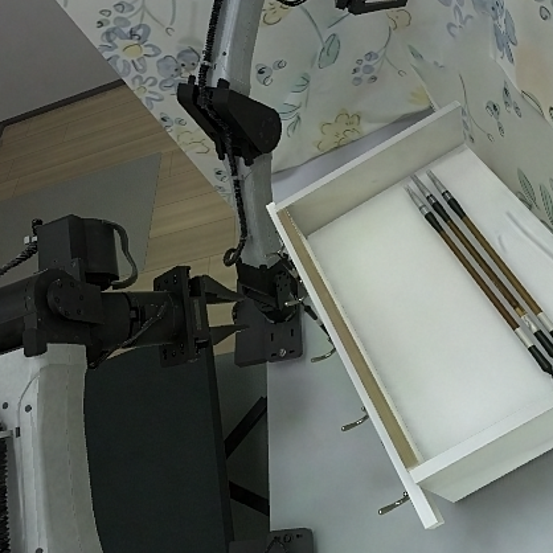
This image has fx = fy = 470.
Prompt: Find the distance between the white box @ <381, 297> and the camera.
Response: approx. 20.1 inches

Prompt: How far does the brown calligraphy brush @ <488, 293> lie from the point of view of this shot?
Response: approx. 18.0 inches

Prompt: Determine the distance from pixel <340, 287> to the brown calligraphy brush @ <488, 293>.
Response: approx. 6.3 inches

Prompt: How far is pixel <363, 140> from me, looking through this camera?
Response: approx. 41.0 inches

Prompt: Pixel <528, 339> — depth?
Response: approx. 16.7 inches

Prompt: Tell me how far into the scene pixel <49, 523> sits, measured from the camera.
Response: approx. 13.7 inches

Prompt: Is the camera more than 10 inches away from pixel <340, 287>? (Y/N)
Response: Y

